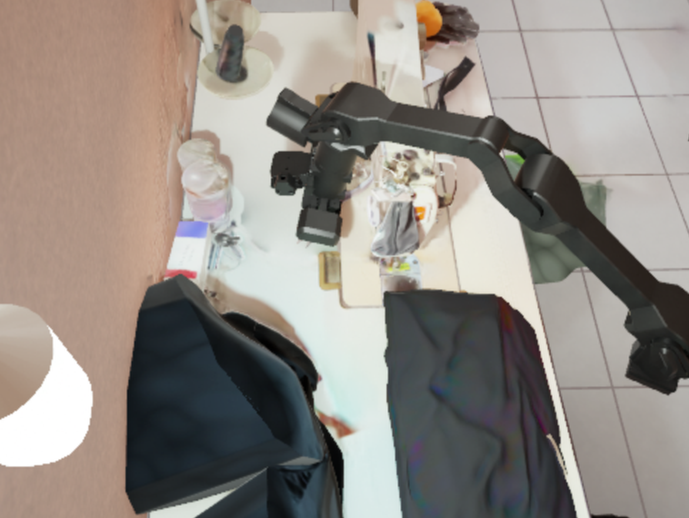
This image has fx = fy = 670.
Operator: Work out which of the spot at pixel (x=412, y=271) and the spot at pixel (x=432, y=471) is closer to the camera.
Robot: The spot at pixel (x=432, y=471).
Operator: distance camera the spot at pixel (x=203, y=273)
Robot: Around 993 millimetres.
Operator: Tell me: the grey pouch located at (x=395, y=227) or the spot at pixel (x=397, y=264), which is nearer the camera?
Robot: The grey pouch located at (x=395, y=227).
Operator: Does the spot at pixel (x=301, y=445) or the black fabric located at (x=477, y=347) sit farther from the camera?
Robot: The black fabric located at (x=477, y=347).
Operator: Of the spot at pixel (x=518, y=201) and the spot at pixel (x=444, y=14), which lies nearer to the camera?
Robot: The spot at pixel (x=518, y=201).
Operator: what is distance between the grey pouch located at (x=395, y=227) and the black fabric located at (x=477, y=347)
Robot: Around 215 millimetres.
